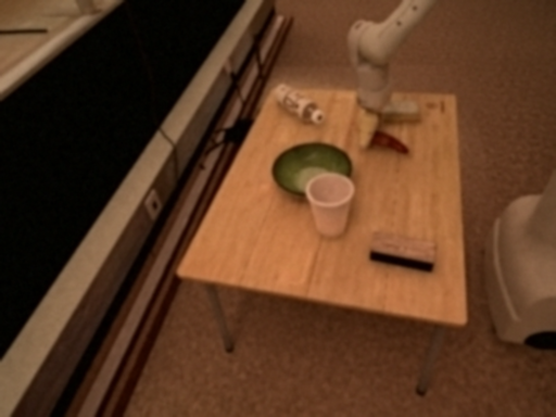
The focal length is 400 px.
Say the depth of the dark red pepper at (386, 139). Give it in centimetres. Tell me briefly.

The camera sees the dark red pepper at (386, 139) at a depth of 111.1 cm.

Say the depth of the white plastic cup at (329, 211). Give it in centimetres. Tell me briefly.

The camera sees the white plastic cup at (329, 211) at a depth of 84.5 cm.

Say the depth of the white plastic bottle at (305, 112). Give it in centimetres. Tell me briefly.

The camera sees the white plastic bottle at (305, 112) at a depth of 122.2 cm.

